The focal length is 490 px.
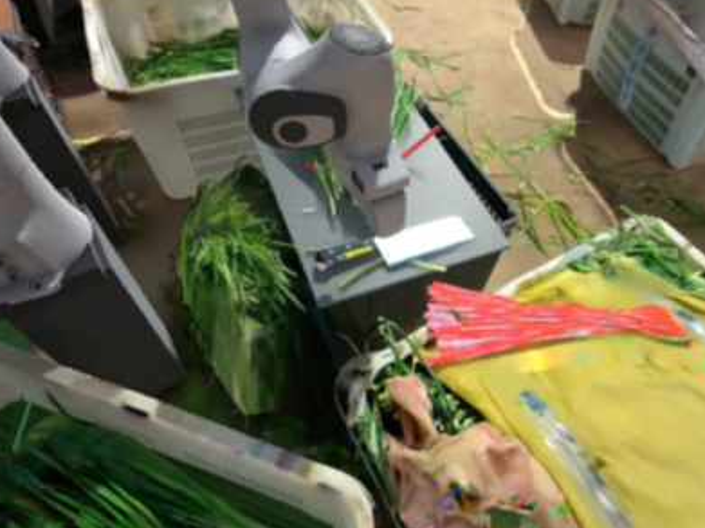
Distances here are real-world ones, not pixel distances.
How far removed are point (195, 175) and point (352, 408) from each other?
2.878 feet

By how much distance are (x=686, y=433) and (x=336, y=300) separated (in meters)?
0.522

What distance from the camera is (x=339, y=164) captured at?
645mm

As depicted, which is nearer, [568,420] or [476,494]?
[476,494]

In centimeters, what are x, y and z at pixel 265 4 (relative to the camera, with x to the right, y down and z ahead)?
(-9.4, -29.5, 56.1)

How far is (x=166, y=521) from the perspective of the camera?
26.00 inches

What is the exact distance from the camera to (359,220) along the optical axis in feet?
2.966

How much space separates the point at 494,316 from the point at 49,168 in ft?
2.992

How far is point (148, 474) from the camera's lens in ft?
2.297

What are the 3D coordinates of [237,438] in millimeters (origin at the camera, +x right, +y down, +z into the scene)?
(-140, 219, 631)

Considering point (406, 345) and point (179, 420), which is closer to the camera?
point (179, 420)

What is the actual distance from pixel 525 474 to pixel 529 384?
0.457 feet

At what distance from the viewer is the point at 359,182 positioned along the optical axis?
620mm

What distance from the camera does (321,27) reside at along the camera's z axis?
5.048 ft

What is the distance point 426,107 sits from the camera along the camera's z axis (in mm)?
1143

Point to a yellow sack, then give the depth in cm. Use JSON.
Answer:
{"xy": [696, 458], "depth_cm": 54.9}

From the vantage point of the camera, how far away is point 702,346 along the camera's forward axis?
0.637 meters

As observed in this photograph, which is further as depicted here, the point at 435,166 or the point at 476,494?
the point at 435,166
